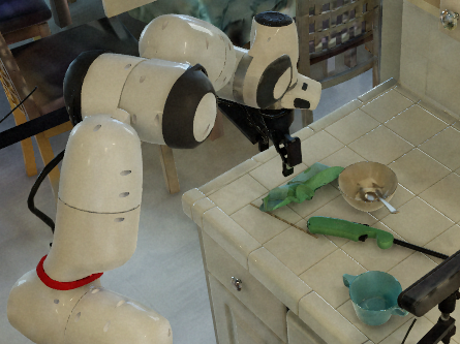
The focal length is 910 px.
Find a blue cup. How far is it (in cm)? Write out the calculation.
Pixel: (374, 303)
Edges: (368, 271), (385, 322)
Size in pixels = sqrt((385 - 368)^2 + (322 - 271)^2) = 54 px
Actual size: about 9.9 cm
Distance = focal length * actual size / size in pixels = 910 * 9.9 / 54 = 166.8 cm
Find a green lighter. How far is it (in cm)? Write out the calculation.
Pixel: (337, 224)
Edges: (307, 221), (433, 250)
Size in pixels = sqrt((433 - 307)^2 + (250 - 221)^2) = 129 px
Actual size: about 26.2 cm
Distance = focal length * actual size / size in pixels = 910 * 26.2 / 129 = 184.8 cm
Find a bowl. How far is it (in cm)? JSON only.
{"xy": [386, 184], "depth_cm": 192.0}
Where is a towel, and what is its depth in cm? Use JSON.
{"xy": [319, 176], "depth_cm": 194.8}
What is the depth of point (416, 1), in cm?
157.7
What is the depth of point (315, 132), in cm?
209.6
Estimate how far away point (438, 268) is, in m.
1.421
